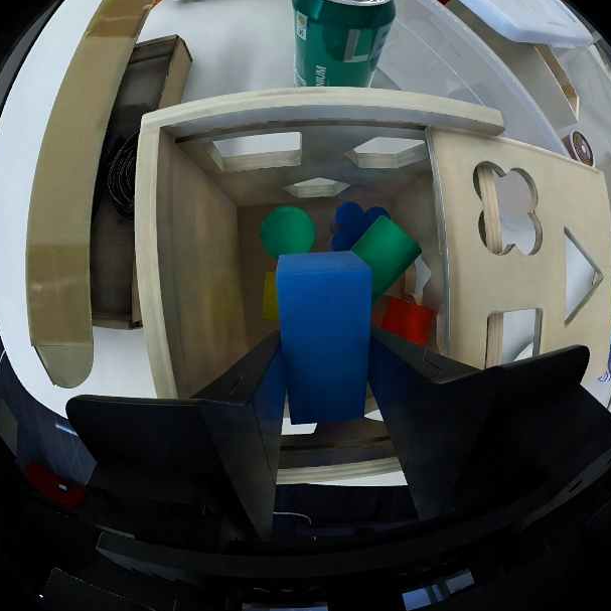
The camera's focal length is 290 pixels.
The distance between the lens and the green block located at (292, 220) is 145 mm.
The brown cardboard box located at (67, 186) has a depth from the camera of 104 mm.
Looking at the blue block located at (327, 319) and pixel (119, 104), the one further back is pixel (119, 104).
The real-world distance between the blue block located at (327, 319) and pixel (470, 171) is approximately 79 mm.
